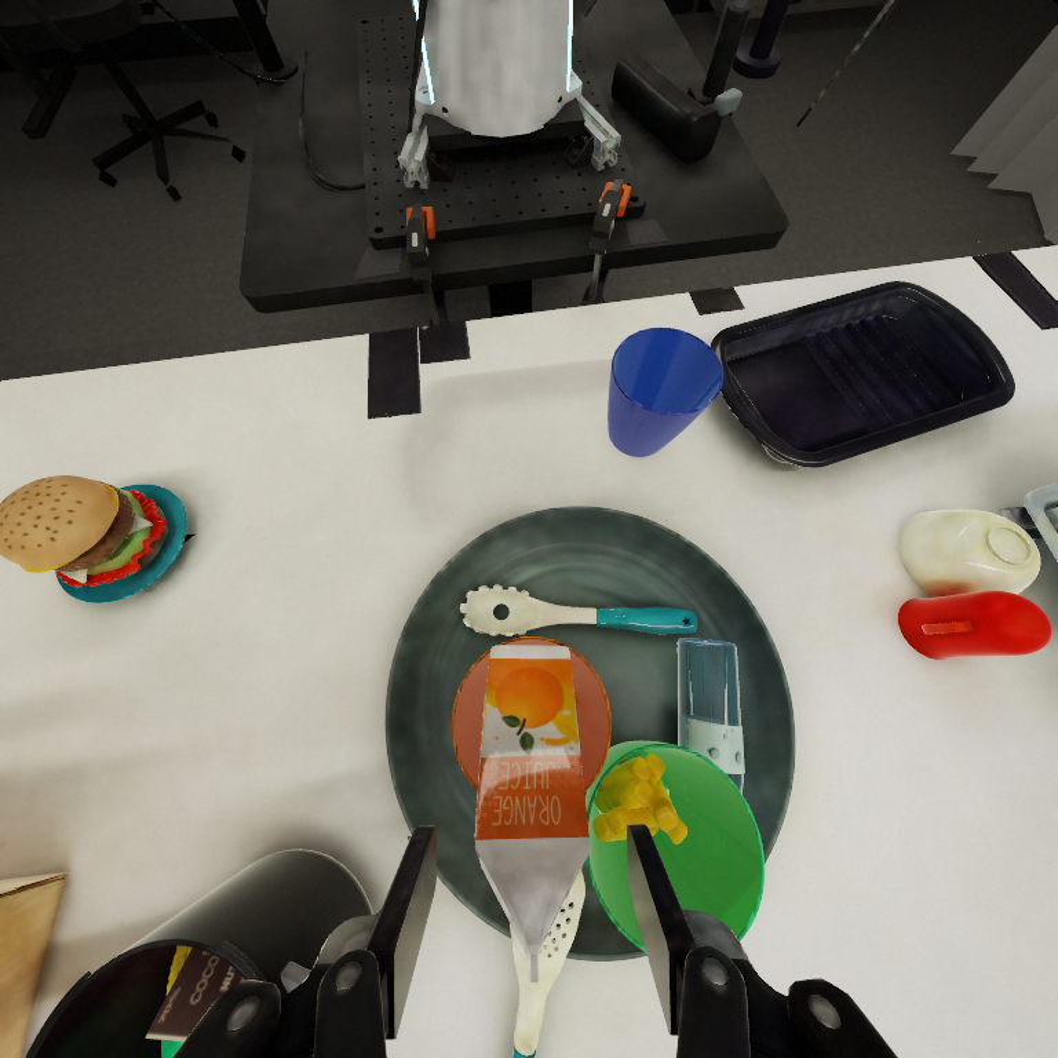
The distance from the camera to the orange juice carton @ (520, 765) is 14.1 cm.
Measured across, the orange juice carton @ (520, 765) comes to 4.0 cm.
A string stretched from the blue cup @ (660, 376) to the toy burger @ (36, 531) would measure 45.0 cm.
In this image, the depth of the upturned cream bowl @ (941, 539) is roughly 27.1 cm.
